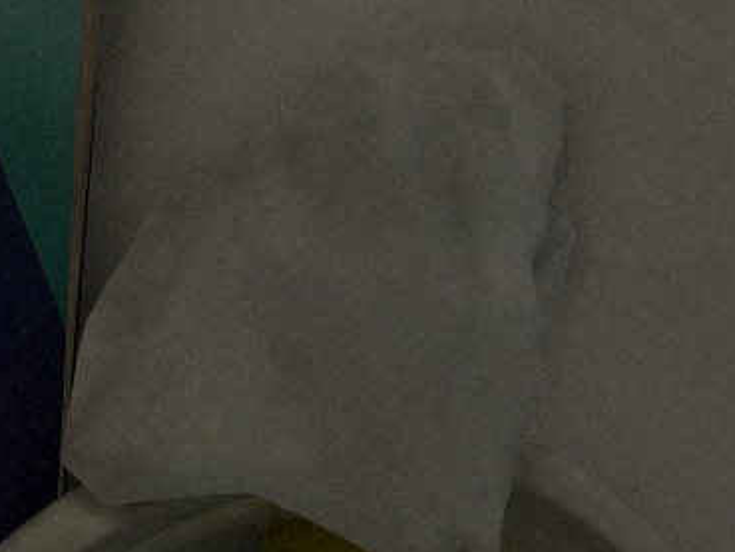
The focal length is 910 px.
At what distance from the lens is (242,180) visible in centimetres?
14.0

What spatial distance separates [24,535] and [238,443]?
0.111 ft

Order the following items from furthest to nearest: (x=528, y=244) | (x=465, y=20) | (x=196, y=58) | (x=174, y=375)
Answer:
1. (x=465, y=20)
2. (x=196, y=58)
3. (x=528, y=244)
4. (x=174, y=375)

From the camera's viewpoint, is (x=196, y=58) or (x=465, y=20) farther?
(x=465, y=20)

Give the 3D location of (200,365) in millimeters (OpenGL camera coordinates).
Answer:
(-22, -12, -119)

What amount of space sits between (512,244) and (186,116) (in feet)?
0.273

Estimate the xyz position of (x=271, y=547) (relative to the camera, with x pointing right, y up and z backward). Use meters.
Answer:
(-0.018, -0.050, -0.164)

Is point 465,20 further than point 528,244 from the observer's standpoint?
Yes

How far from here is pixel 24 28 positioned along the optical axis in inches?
5.84

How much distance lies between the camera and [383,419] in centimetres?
11.9

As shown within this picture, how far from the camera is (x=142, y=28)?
20.0 cm

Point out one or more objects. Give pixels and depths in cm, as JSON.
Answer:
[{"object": "crumpled napkin", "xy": [437, 240], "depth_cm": 13.9}]

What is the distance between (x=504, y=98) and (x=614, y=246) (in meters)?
0.081

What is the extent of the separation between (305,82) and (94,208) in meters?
0.055

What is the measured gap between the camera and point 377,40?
0.217 meters

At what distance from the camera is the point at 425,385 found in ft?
0.407

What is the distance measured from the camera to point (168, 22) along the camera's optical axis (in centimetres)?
20.2

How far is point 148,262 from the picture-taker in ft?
0.431
